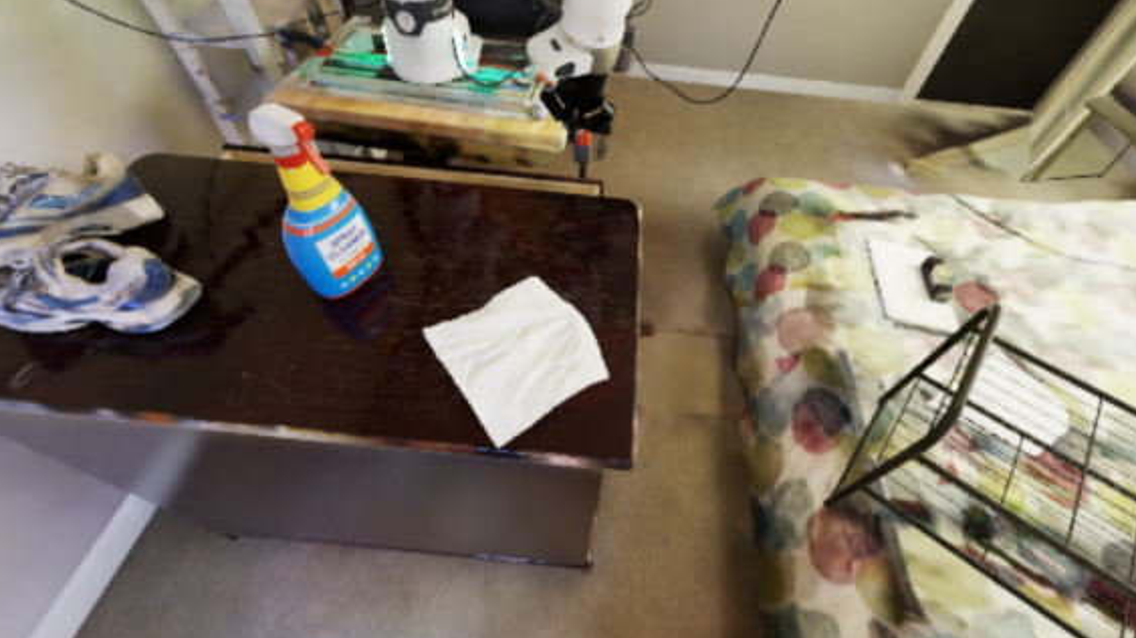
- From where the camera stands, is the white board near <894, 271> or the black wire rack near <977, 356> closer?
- the black wire rack
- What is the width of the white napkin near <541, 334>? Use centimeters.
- 19.6 cm
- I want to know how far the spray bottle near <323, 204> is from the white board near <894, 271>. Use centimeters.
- 135.1 cm
